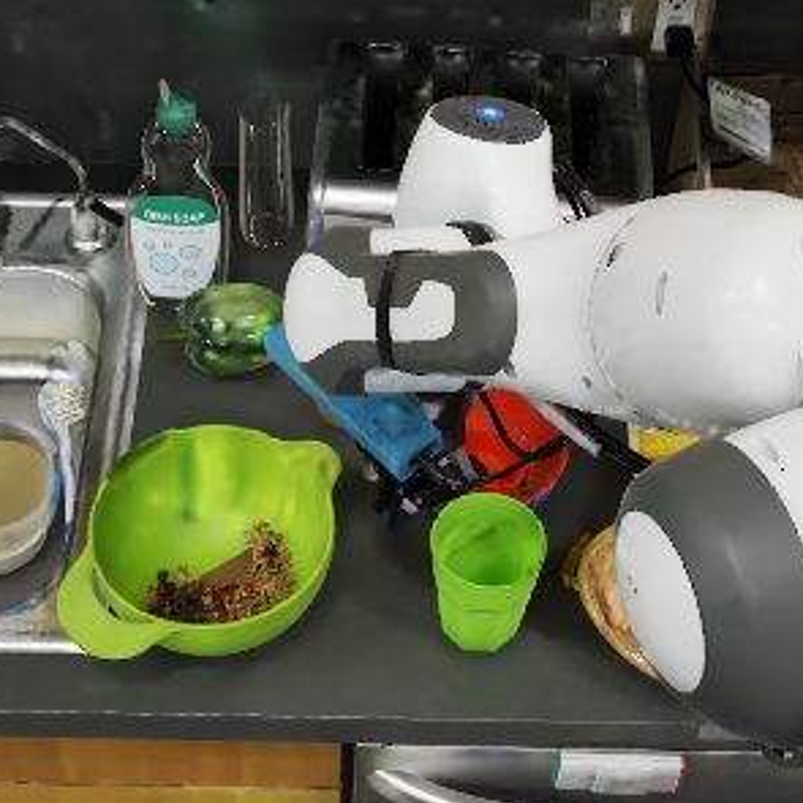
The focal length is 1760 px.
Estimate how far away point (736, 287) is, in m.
0.681
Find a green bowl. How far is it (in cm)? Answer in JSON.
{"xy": [273, 494], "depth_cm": 141.6}
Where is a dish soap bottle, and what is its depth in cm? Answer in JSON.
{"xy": [156, 243], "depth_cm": 153.1}
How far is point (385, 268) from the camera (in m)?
0.904
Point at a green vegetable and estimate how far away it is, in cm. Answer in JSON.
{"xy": [213, 314], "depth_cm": 150.1}
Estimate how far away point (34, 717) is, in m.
1.323
